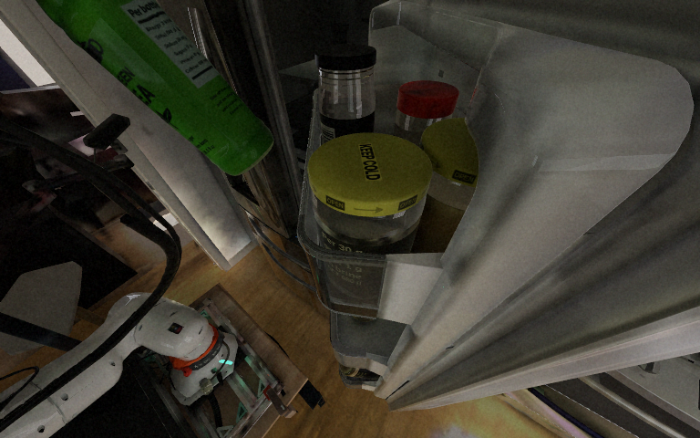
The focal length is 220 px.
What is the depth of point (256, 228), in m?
1.20
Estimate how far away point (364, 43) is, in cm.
101.3
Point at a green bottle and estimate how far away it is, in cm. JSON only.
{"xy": [131, 43], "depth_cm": 15.0}
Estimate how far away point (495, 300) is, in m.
0.12
